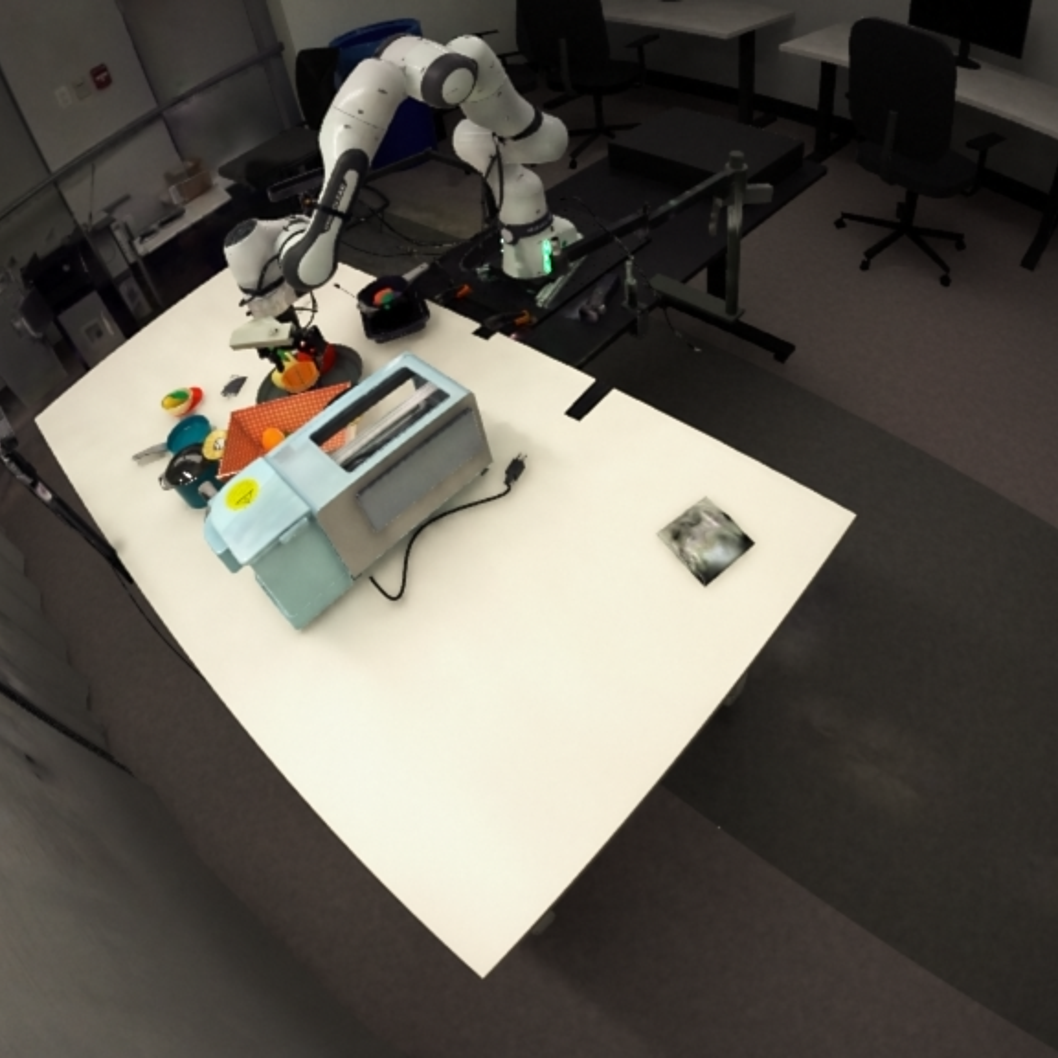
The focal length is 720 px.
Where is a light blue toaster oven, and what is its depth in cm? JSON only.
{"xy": [274, 529], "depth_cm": 98.5}
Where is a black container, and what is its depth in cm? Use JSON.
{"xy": [401, 307], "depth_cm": 154.1}
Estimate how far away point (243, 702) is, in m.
1.057
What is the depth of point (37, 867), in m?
0.797
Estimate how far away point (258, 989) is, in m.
1.105
